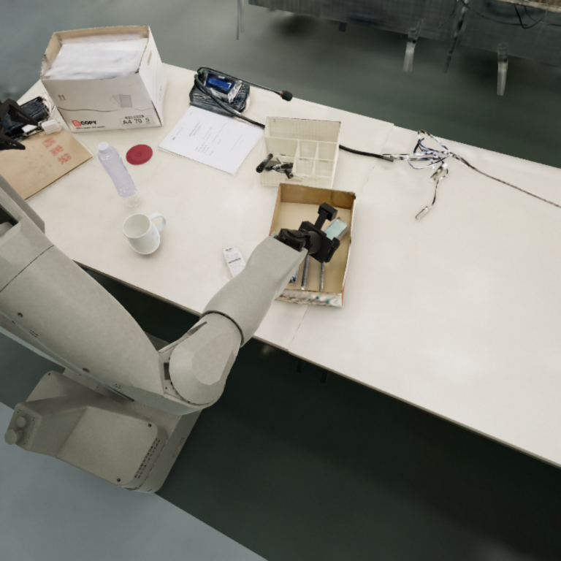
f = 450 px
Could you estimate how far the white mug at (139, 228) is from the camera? 132 cm or so.
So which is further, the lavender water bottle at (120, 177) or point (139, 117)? Point (139, 117) is the farther one.
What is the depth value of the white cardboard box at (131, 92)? Around 142 cm.
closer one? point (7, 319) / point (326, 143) That's point (7, 319).
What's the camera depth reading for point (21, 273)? 58 cm from the camera.
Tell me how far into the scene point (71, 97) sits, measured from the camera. 144 cm.
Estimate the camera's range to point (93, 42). 151 cm or so.
